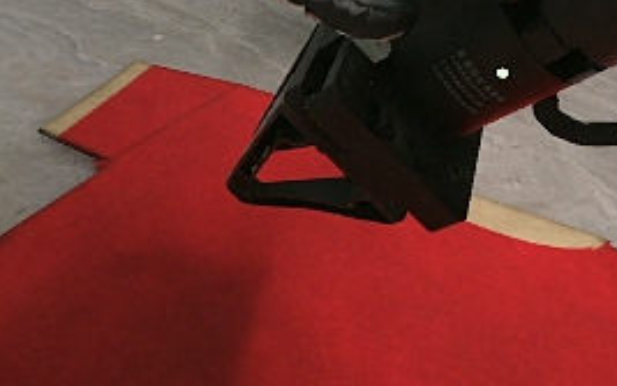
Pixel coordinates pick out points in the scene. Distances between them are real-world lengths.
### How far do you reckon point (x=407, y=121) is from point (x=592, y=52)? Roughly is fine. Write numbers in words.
Six centimetres

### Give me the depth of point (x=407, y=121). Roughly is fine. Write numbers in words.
Twenty-four centimetres

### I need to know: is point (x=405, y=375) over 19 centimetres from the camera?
Yes

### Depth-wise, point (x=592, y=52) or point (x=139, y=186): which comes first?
Point (x=592, y=52)

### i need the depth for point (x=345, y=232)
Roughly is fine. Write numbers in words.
Thirty-eight centimetres

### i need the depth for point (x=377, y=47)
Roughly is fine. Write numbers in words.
Twenty-three centimetres

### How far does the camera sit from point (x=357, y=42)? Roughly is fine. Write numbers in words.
Twenty-three centimetres

